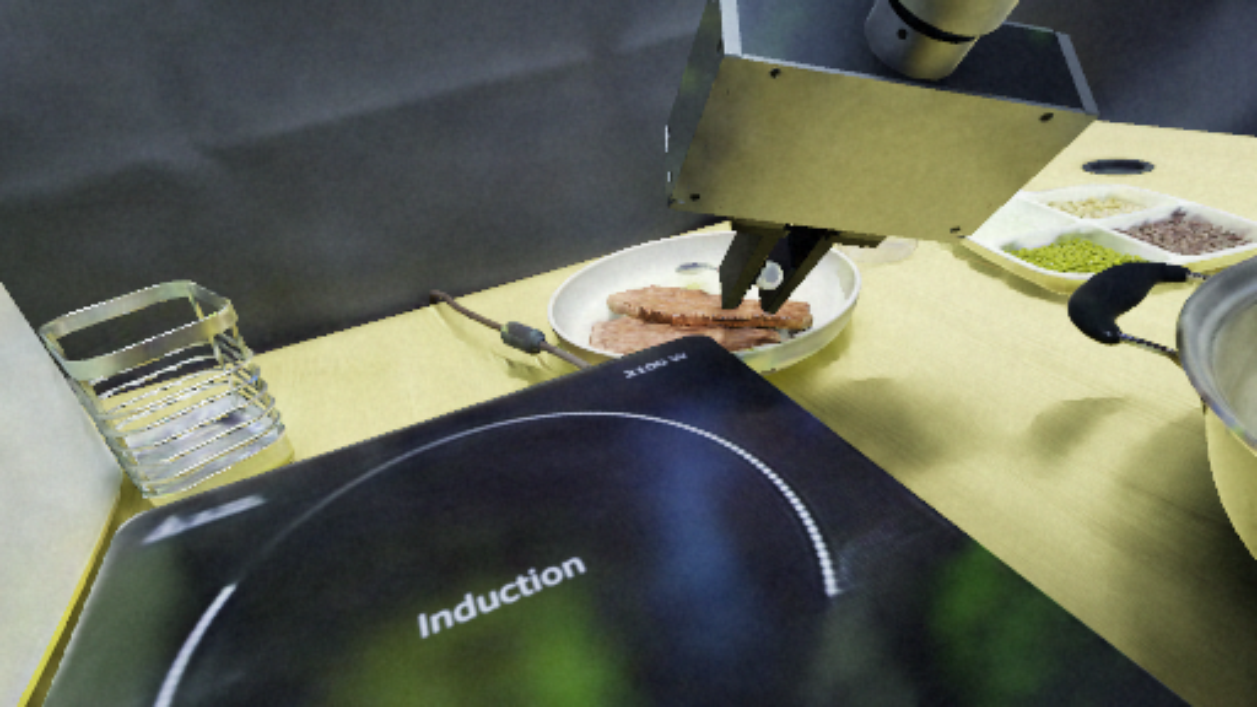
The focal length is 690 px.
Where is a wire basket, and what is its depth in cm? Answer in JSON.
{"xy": [207, 430], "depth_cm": 44.0}
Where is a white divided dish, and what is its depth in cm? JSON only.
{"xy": [1039, 219], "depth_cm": 55.1}
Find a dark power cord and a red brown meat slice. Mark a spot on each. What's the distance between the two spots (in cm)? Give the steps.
Dark power cord: at (524, 337), depth ≈ 44.1 cm
Red brown meat slice: at (649, 310), depth ≈ 47.3 cm
Offset in the image plane ≈ 8.4 cm
Depth offset = 47.3 - 44.1 = 3.2 cm
Total distance = √(offset in the image plane² + depth offset²) = √(8.4² + 3.2²) = 9.0 cm
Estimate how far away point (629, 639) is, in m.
0.203
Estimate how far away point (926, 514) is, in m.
0.230
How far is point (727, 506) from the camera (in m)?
0.247
